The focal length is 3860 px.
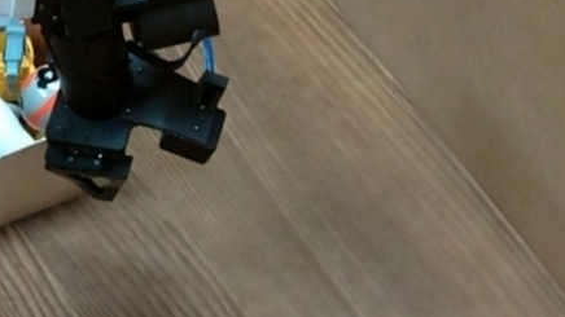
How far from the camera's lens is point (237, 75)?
132.64 inches

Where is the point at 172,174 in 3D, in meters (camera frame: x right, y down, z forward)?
(-0.093, 0.013, 3.288)

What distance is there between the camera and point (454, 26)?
127.28 inches

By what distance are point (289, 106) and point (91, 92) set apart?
1.347 feet

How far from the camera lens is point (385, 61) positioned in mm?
3380

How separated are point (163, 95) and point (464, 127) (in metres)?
0.378

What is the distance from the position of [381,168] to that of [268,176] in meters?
0.098

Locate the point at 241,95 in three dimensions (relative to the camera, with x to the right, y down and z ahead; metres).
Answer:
(-0.035, -0.055, 3.354)

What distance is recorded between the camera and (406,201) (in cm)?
328.3

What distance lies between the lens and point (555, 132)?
3.136 meters

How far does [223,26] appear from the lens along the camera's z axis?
11.180ft

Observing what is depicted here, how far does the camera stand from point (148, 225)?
324.8 centimetres

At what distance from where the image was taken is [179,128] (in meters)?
2.988

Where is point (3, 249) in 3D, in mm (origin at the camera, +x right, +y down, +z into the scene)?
(-233, 76, 3222)

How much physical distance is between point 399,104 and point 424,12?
115mm

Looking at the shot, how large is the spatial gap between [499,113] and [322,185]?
0.576 feet

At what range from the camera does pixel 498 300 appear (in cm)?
321.5

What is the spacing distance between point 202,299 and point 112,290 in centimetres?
7.6
